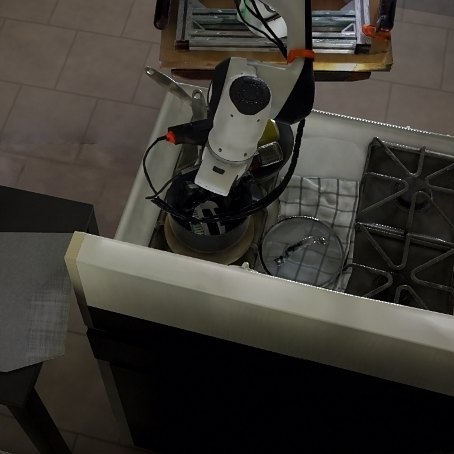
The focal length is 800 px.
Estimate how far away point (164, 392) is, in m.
1.785
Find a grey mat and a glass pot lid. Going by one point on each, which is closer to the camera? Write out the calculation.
Grey mat: at (30, 302), depth ≈ 179.7 cm
Glass pot lid: at (299, 253), depth ≈ 159.9 cm
Compare the depths: 159.9 < 179.7
Closer to the camera: glass pot lid
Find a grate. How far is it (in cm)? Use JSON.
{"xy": [421, 157], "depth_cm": 168.6}
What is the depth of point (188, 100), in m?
1.715
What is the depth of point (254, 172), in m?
1.689
